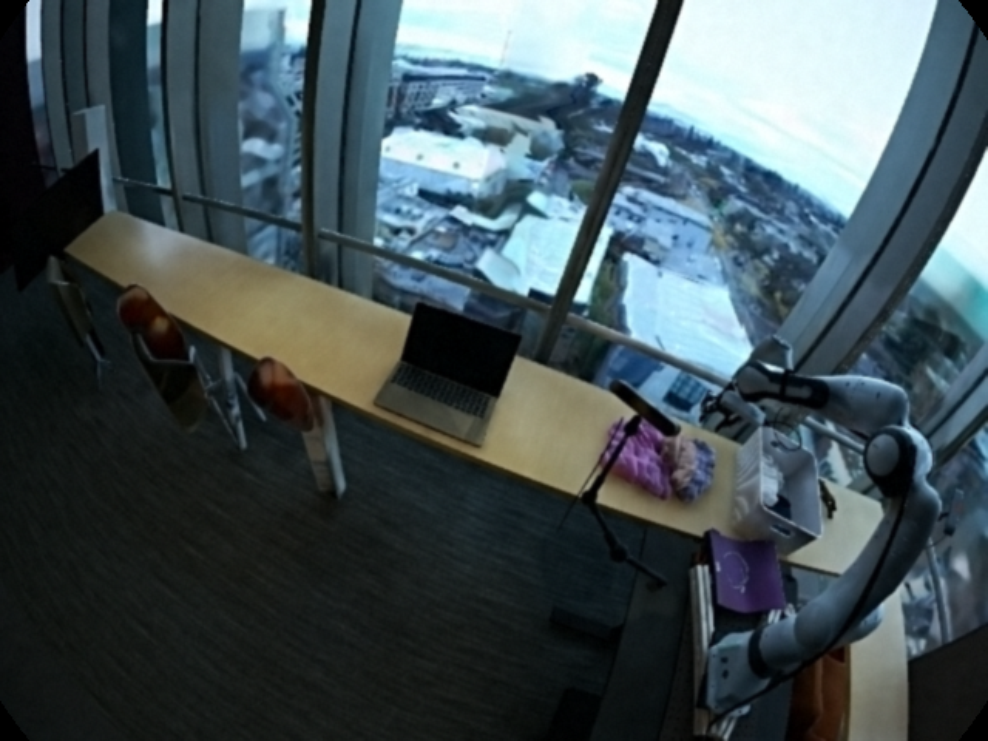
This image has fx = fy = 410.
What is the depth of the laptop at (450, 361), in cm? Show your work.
Actual size ≈ 34.5 cm
Opposite edges: (426, 427), (467, 316)
Apparent size = √((467 - 426)² + (427 - 316)²) = 118 px
Distance = focal length · actual size / apparent size = 410 · 34.5 / 118 = 119.9 cm
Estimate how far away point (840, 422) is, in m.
0.606
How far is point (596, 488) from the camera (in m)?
0.861
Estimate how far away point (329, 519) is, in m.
1.576
